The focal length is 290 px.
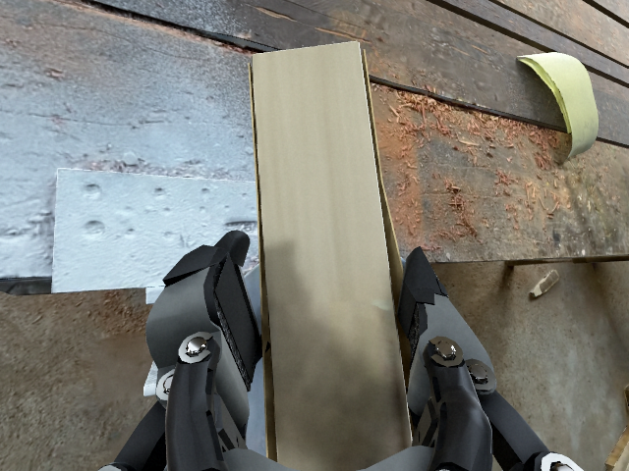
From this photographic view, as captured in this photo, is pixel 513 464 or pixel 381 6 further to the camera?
pixel 381 6

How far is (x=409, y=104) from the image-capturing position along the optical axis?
16.05 inches

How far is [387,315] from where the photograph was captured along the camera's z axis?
0.390 feet

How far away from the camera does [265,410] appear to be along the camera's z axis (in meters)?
0.118

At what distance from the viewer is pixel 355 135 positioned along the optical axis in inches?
4.99

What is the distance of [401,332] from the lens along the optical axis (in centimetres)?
13.0

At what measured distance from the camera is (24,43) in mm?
237

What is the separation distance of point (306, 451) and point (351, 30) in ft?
1.453

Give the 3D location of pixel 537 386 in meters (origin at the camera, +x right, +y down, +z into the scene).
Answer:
(1.142, 0.774, 1.511)

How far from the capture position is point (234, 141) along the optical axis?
11.68 inches

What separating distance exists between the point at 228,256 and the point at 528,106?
641mm

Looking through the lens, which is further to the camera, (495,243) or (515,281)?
(515,281)

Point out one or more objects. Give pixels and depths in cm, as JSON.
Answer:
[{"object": "yellow-green curved sheet", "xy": [577, 93], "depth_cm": 53.3}]

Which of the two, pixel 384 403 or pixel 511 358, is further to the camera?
pixel 511 358

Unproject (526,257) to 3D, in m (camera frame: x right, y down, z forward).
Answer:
(0.331, 0.035, 0.461)

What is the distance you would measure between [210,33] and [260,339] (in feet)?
1.059

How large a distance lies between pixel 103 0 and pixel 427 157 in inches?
15.24

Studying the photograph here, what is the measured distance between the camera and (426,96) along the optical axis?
423 millimetres
